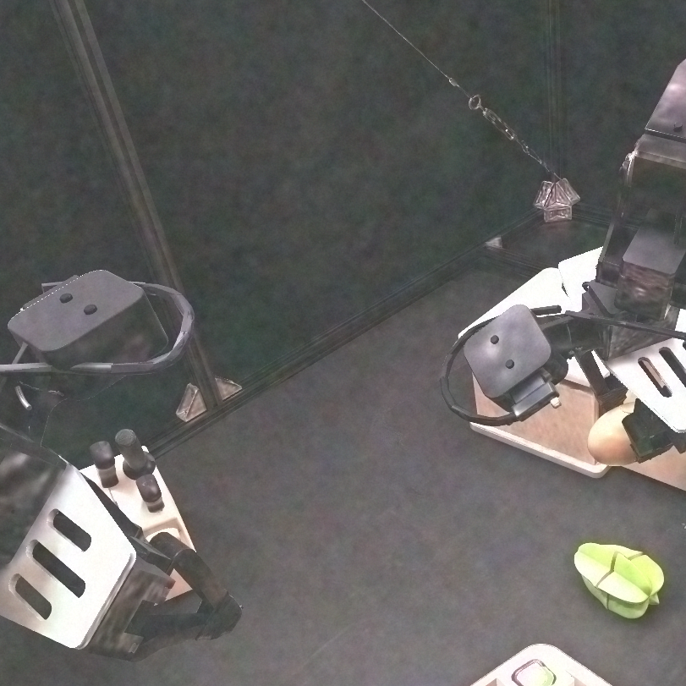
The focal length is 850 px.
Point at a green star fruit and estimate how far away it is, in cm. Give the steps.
Location: (625, 598)
Endpoints: (616, 613), (650, 559)
Apparent span = √((650 − 616)² + (613 − 559)²) = 64 px
True span ≈ 4.8 cm
Distance = focal length × true span ÷ apparent span = 850 × 4.8 ÷ 64 = 63.8 cm
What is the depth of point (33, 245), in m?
0.739
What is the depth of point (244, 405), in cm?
93.8
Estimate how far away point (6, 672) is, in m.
0.683
